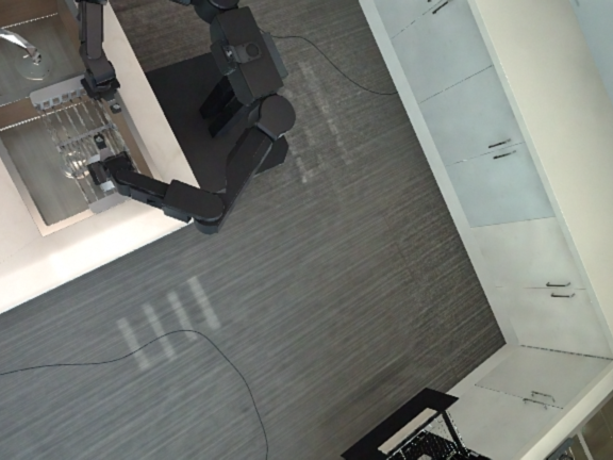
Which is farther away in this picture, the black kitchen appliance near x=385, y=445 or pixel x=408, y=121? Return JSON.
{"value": "pixel x=408, y=121"}
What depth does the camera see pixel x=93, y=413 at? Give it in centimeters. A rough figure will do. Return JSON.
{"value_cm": 222}
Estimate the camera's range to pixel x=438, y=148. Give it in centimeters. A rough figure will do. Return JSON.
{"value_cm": 299}
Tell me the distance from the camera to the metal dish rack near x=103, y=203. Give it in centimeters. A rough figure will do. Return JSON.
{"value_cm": 157}
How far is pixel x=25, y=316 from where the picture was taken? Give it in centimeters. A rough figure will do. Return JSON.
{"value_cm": 214}
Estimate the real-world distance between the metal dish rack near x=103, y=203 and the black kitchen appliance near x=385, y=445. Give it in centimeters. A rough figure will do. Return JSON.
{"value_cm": 153}
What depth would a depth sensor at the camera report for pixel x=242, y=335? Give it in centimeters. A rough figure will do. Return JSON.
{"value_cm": 253}
